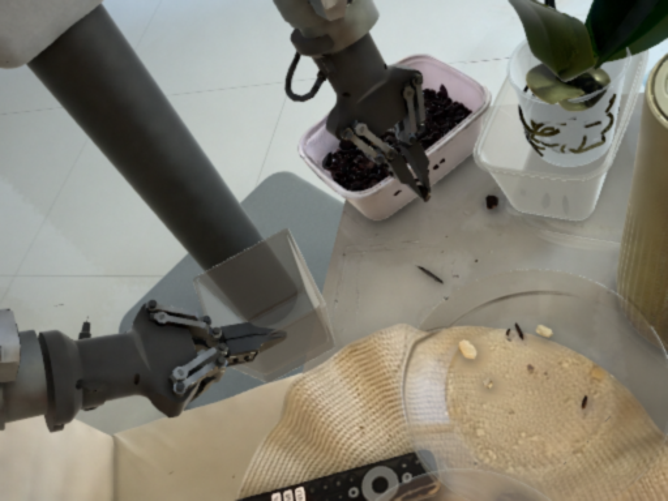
Where along the depth axis is the clear square container @ (238, 295), counting from the camera?
26.5 in
Where along the depth axis is the clear plate @ (615, 371), counting from the camera?
23.1 in
Where along the depth axis is the point at (242, 247), counting from the camera?
48.6 in
Where along the depth axis is the potted orchid @ (561, 55), counting from the camera?
22.3 in
Where along the depth axis is the point at (277, 441), counting from the camera?
25.9 in
